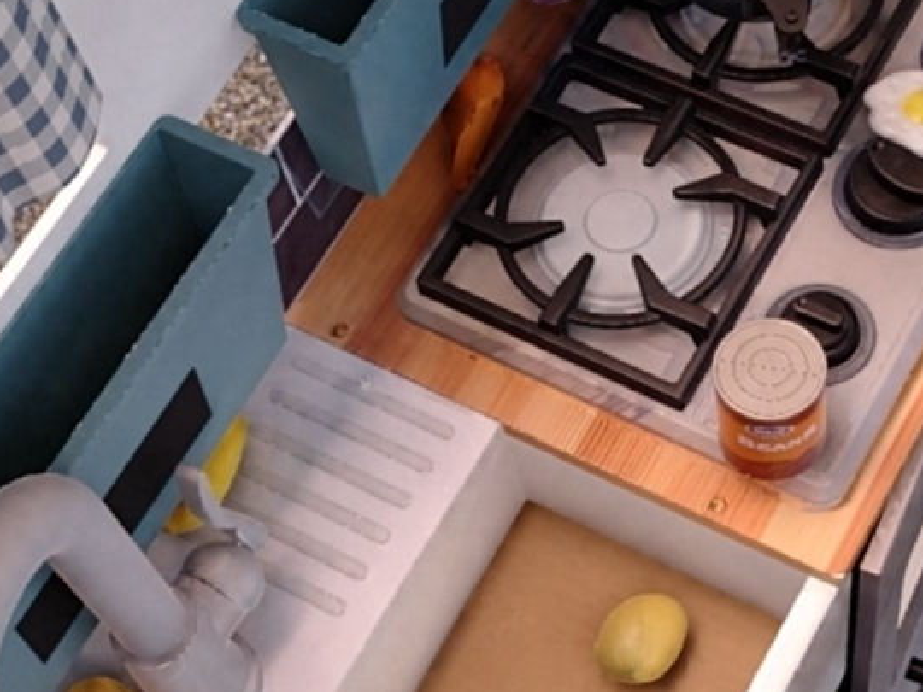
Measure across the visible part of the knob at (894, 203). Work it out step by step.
Real span ~ 3.7 cm
Edges: (885, 233), (911, 150)
Span in the image = sqrt((911 - 885)**2 + (233 - 150)**2) = 87 px
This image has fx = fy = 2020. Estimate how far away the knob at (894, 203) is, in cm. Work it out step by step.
Distance from the camera = focal length * real span / span in the image = 2020 * 3.7 / 87 = 85.9 cm
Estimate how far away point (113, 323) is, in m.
0.775
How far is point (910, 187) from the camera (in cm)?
86.6
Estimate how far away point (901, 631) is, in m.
1.129
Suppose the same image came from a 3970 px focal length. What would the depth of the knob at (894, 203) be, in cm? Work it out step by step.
Distance from the camera = focal length * real span / span in the image = 3970 * 3.7 / 87 = 168.8 cm
